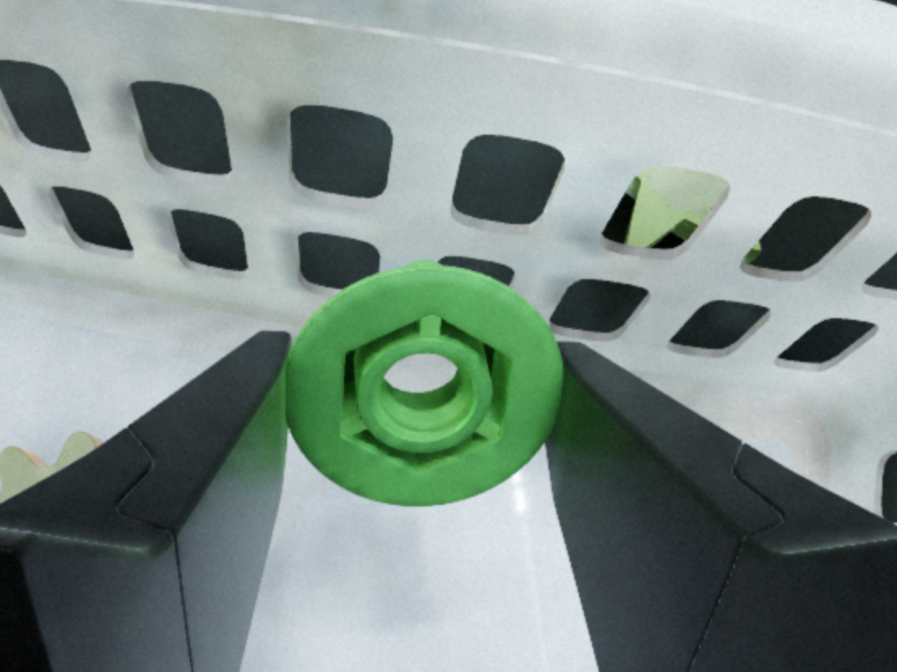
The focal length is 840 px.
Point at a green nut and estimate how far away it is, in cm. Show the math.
Position in the image: (406, 460)
Opposite edges: (285, 383), (562, 383)
Size in the image = 562 - 285 = 277 px
Physical size: about 3.3 cm
Depth = focal length * physical size / size in the image = 840 * 3.3 / 277 = 10.0 cm
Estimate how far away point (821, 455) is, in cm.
17.4
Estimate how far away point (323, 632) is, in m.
0.16
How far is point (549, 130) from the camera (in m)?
0.11
